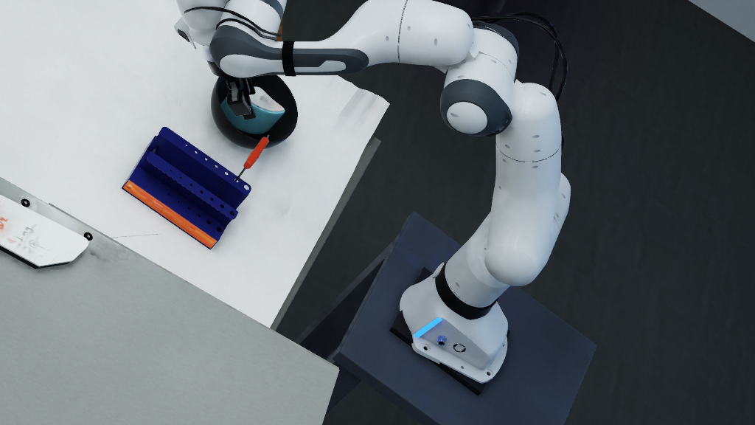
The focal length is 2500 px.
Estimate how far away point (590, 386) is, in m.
5.853
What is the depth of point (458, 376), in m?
4.539
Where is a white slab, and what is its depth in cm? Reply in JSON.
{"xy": [61, 244], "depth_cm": 393.7}
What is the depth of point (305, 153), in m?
4.599
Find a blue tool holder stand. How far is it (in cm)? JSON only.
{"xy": [163, 170], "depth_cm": 429.2}
